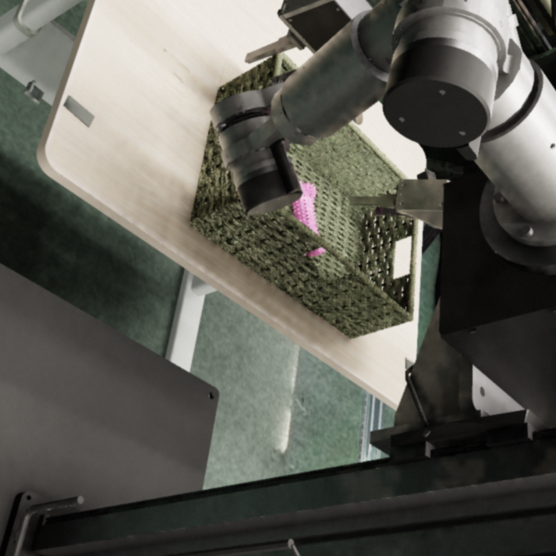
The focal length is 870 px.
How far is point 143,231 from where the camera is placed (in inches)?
44.20

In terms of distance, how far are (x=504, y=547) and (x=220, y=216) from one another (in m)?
0.588

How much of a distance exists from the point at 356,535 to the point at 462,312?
0.873ft

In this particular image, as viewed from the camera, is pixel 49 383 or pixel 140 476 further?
pixel 140 476

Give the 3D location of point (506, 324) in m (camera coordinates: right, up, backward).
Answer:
(0.201, -0.040, -0.755)

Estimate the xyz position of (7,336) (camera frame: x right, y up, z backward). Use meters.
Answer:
(-0.376, -0.082, -1.264)

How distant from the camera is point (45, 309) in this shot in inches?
52.24

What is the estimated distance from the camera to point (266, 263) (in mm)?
1255

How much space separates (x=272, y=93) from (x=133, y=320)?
111.4 cm

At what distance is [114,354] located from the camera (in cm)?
140.5

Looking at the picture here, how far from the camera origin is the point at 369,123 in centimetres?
165.8

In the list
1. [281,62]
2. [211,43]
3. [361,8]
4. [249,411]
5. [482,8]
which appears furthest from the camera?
[249,411]

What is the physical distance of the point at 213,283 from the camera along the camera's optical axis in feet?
3.974

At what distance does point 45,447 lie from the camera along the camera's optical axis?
4.145 ft

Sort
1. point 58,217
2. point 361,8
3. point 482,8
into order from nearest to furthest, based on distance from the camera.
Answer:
1. point 482,8
2. point 361,8
3. point 58,217

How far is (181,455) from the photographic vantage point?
1458 mm

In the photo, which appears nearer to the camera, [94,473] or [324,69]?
[324,69]

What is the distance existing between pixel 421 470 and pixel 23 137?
1281 millimetres

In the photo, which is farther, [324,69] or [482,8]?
[324,69]

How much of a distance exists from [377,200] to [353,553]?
565 mm

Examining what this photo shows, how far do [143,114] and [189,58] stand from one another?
0.154 metres

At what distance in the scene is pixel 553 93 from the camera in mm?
641

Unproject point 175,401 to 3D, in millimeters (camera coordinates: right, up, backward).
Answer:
(-170, -206, -1479)
